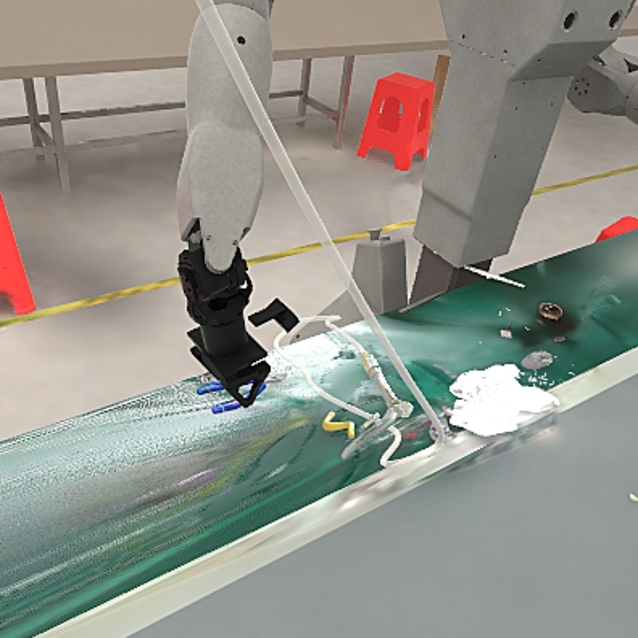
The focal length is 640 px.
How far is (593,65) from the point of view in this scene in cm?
136.5

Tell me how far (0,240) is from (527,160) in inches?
66.73

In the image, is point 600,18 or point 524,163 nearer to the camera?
point 600,18

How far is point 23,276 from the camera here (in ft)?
7.30

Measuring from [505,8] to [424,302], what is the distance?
20.67 inches

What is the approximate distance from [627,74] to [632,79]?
0.051 feet

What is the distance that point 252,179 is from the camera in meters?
0.75

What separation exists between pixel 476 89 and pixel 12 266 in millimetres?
1679

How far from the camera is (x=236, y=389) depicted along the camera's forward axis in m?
0.81

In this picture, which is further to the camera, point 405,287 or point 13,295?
point 13,295

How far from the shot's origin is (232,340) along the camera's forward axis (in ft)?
2.62

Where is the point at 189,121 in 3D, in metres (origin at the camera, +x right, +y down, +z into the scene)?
(-0.156, -0.237, 0.774)

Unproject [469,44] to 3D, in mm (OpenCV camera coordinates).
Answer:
(277, -504, 1205)

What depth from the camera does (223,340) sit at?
794 millimetres

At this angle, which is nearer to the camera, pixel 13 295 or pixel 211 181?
pixel 211 181

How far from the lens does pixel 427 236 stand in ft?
4.70

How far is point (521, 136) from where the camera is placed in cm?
125.5
